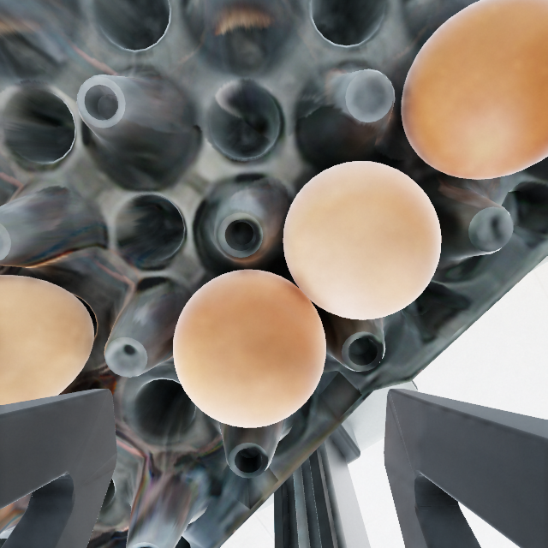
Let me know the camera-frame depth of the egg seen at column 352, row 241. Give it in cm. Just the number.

7.7

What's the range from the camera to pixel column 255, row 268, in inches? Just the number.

4.9

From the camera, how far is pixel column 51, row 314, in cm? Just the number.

10.0

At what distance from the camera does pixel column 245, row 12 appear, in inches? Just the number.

3.9

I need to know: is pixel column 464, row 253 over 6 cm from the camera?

yep

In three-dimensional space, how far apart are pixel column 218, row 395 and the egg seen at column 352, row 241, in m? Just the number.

0.041

